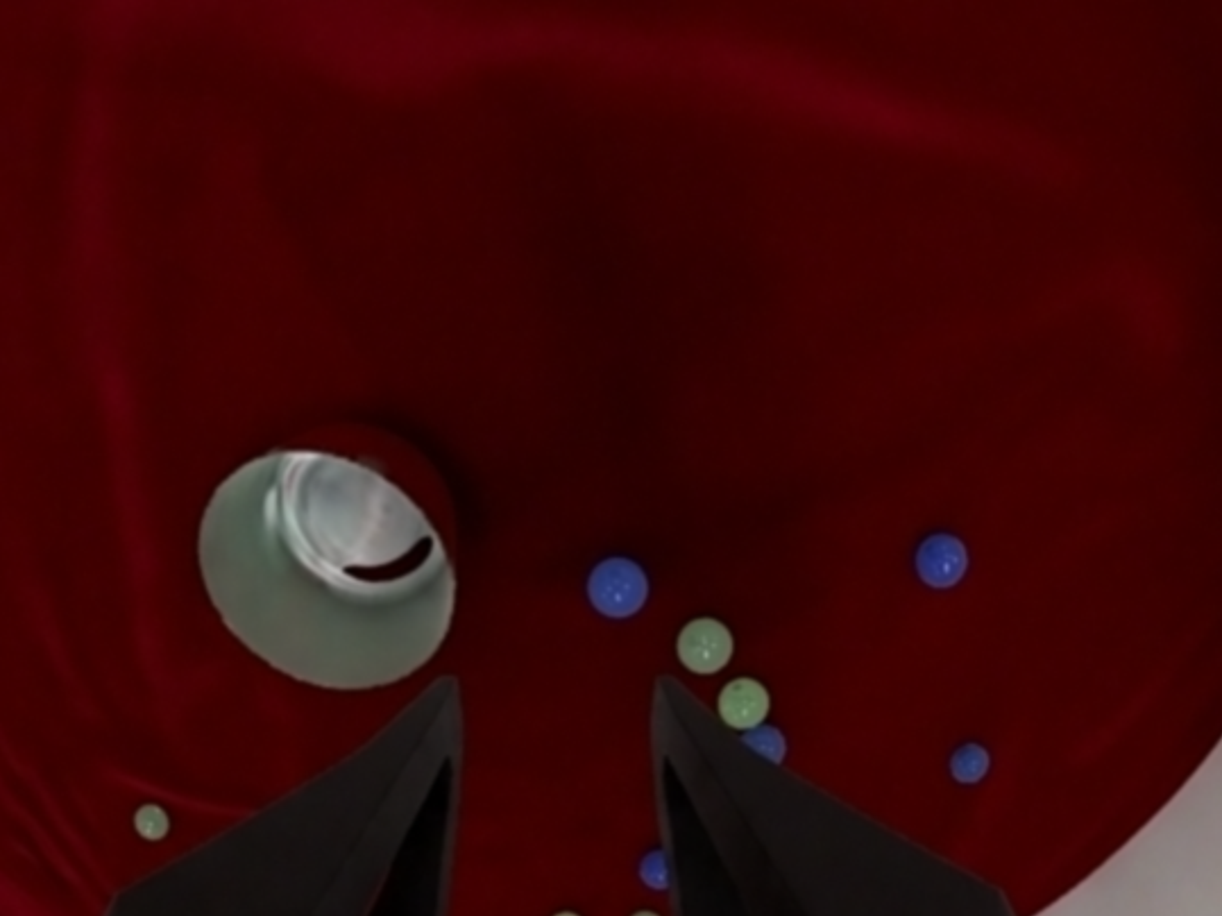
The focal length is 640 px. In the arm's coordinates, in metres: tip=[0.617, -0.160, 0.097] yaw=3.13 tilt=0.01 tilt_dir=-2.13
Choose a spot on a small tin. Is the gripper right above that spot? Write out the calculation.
Small tin: pixel (270, 522)
Going straight down, the gripper lands at: (556, 586)
Offset right in the picture: about -0.066 m
Offset up in the picture: about 0.019 m
Picture right, in the arm's axes = (cos(yaw), sin(yaw)) = (cos(3.13), sin(3.13)) = (-1.000, 0.012)
Picture up, in the arm's axes = (-sin(yaw), cos(yaw)) = (-0.012, -1.000)
Move = offset right * picture right + offset up * picture up = -0.066 * (-1.000, 0.012) + 0.019 * (-0.012, -1.000) = (0.066, -0.020) m
Goal = tip + move = (0.617, -0.160) + (0.066, -0.020) = (0.683, -0.180) m
Distance to move = sqrt(0.066^2 + (-0.020)^2) = 0.069 m
Lined up (within 0.02 m)? 0.069 >= 0.02, so no
